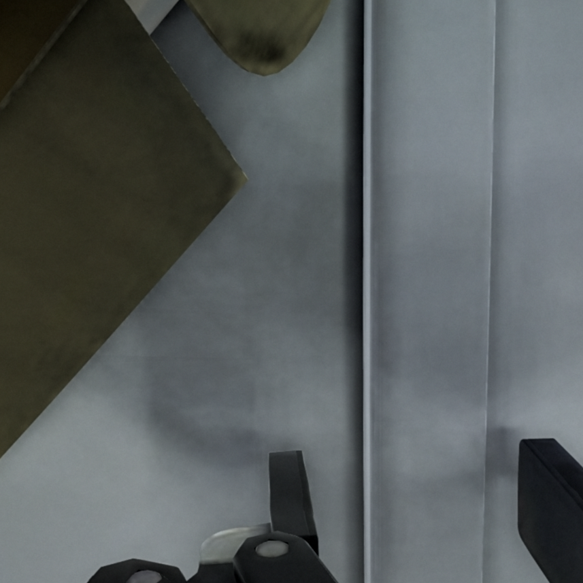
Tell me how far into the scene the spot at pixel (96, 16) sits, measured from the camera. Use m. Answer in a sentence. Answer: Looking through the camera, the spot at pixel (96, 16) is about 0.110 m away.
Tell me how far into the scene the spot at pixel (301, 326) sits, measured from the camera. Use m. Answer in a sentence. Answer: Looking through the camera, the spot at pixel (301, 326) is about 0.181 m away.
Tell me how far into the scene the spot at pixel (274, 330) sits, measured from the camera. Use m. Answer in a sentence. Answer: Looking through the camera, the spot at pixel (274, 330) is about 0.181 m away.
Tell me how far into the scene the spot at pixel (342, 505) sits, measured from the camera. Use m. Answer in a sentence. Answer: Looking through the camera, the spot at pixel (342, 505) is about 0.190 m away.
